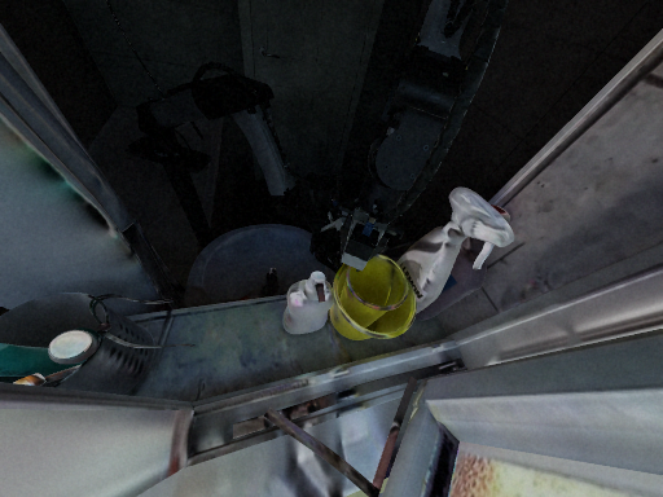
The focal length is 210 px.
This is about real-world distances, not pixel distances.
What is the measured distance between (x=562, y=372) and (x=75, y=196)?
1.558 ft

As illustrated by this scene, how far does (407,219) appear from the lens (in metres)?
1.758

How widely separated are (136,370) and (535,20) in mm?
1681

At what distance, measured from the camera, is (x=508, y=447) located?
219mm

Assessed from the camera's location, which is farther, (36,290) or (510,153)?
(510,153)

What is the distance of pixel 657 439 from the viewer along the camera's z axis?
127 millimetres

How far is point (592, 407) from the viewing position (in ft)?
0.491

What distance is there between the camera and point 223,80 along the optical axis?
0.414m

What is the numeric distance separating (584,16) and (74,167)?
1490mm

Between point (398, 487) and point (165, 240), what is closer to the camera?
point (398, 487)

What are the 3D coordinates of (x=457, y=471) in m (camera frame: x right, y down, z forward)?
(0.150, 0.265, 0.255)

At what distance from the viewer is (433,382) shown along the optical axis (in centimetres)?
33.4

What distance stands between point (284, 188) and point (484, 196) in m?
1.127

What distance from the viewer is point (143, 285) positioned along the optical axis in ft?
1.200

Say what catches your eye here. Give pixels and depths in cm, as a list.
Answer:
- white soap bottle (311, 320): 36.8 cm
- white spray bottle (435, 250): 34.6 cm

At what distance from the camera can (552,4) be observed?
830 mm

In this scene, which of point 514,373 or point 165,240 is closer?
point 514,373

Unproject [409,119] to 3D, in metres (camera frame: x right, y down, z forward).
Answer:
(0.071, -0.116, 0.194)
